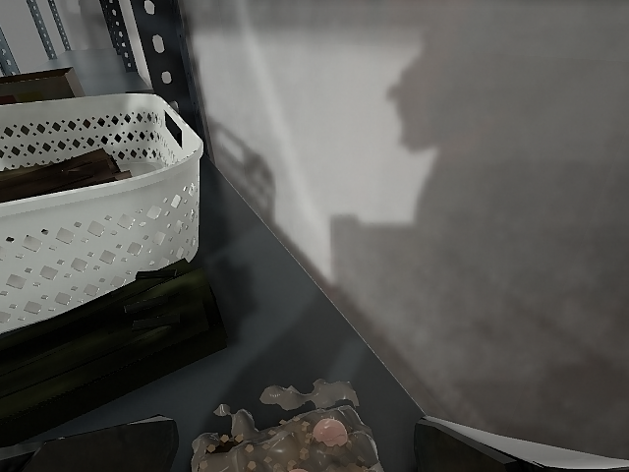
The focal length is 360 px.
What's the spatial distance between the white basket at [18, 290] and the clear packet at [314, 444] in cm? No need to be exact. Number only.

14

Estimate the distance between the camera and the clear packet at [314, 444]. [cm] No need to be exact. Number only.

11

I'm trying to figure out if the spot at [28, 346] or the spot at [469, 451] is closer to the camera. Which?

spot at [469, 451]

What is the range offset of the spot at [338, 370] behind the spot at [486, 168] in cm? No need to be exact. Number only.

5

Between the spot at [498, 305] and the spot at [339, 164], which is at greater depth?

spot at [339, 164]

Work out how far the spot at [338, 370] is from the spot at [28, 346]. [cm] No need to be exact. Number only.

12

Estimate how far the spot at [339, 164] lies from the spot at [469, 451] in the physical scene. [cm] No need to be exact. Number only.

12

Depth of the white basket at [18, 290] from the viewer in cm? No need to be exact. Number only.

16

